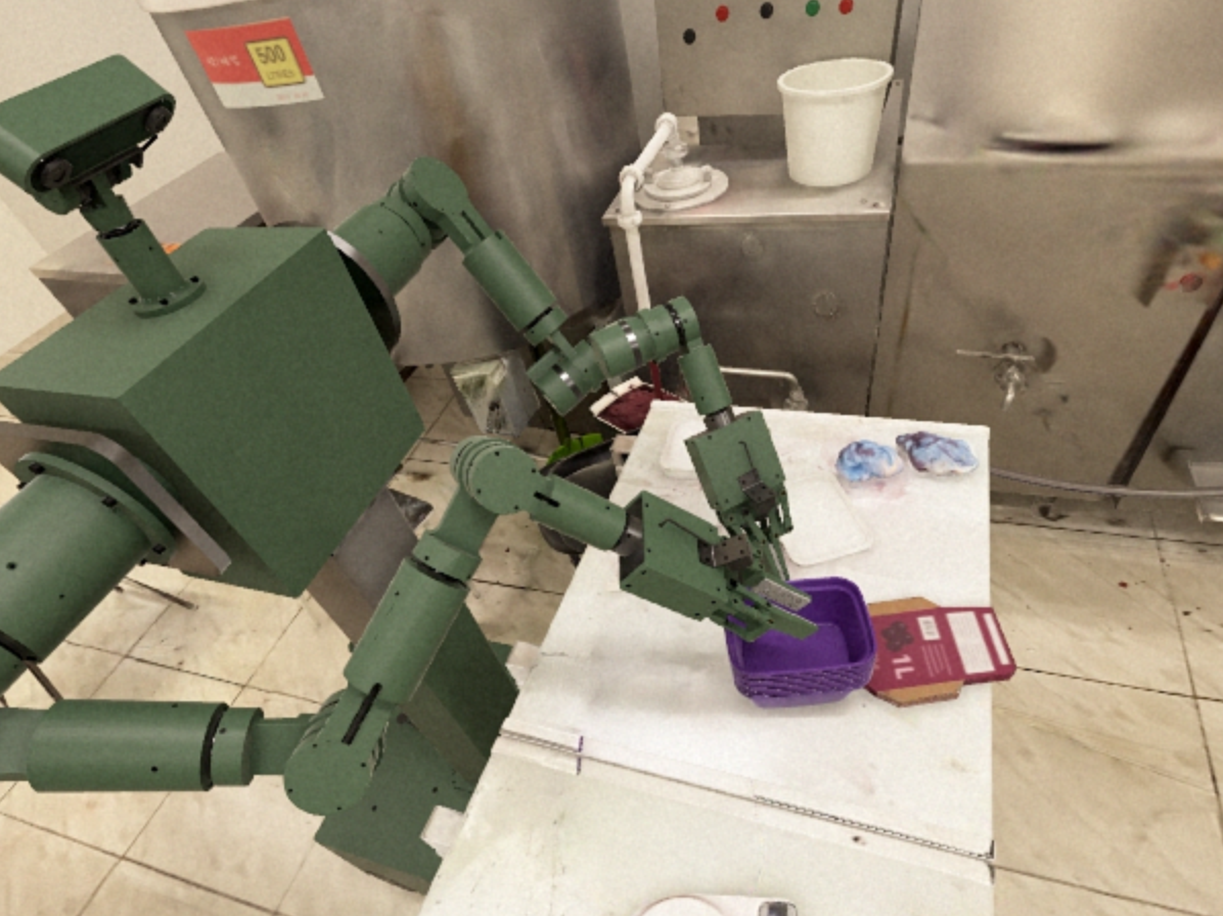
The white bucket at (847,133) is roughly 20 cm across.
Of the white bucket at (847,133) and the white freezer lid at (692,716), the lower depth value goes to the white freezer lid.
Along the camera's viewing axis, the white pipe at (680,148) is 158 cm out.
